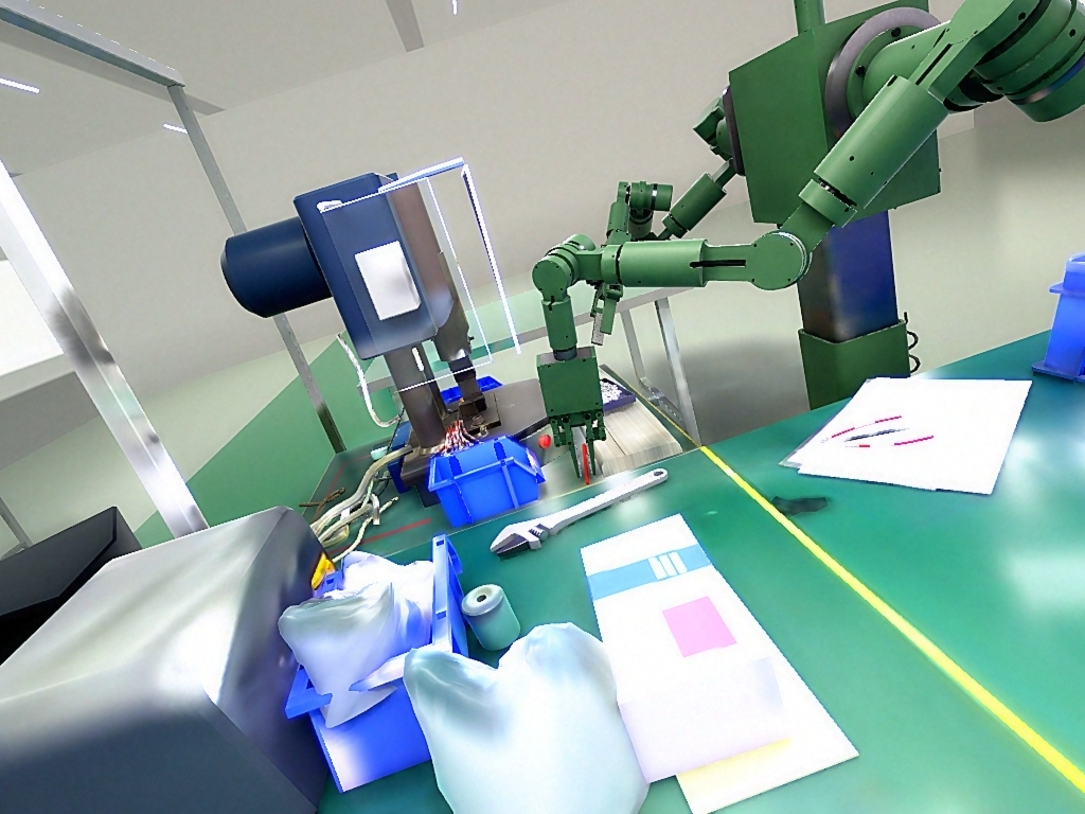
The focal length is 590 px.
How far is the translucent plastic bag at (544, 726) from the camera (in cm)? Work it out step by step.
True size ≈ 15.1 cm
Opposite edges: (428, 747), (620, 714)
Size in pixels = √((620 − 428)² + (747 − 714)²) = 195 px
Depth = focal length × true size / size in pixels = 590 × 15.1 / 195 = 45.7 cm
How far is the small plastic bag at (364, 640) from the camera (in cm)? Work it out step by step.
True size ≈ 12.2 cm
Opposite edges: (305, 670), (423, 611)
Size in pixels = √((423 − 305)² + (670 − 611)²) = 132 px
Depth = focal length × true size / size in pixels = 590 × 12.2 / 132 = 54.5 cm
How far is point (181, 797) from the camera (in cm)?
51.7
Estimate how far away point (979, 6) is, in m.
0.630
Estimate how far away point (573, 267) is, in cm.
85.3
